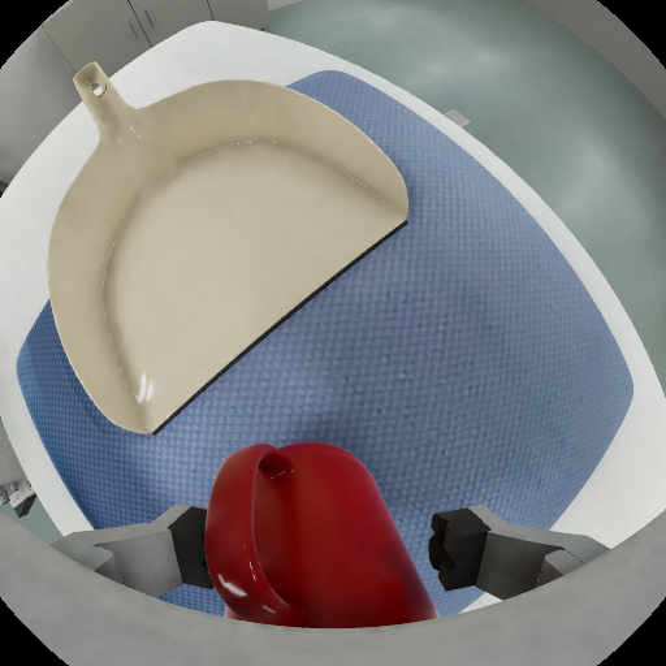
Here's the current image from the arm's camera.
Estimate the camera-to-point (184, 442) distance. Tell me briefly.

That's 15.6 centimeters.

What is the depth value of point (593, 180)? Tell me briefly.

About 102.9 centimeters.

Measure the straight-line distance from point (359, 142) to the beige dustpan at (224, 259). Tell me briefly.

Straight line: 11.0 centimeters.

